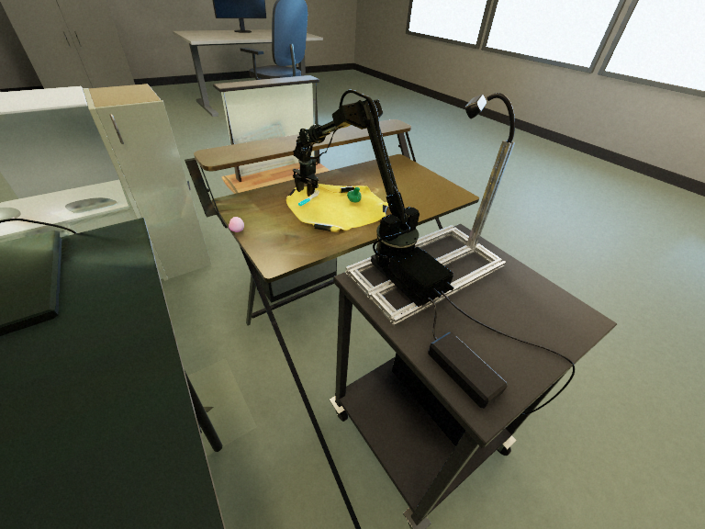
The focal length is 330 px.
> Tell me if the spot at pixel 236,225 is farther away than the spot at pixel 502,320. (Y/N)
Y
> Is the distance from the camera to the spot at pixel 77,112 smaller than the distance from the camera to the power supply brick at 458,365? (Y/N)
N
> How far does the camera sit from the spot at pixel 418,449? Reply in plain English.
Close to 106.7 cm.
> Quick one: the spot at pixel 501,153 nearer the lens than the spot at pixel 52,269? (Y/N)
Y
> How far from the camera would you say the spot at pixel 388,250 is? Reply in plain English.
I'd estimate 76.5 cm.
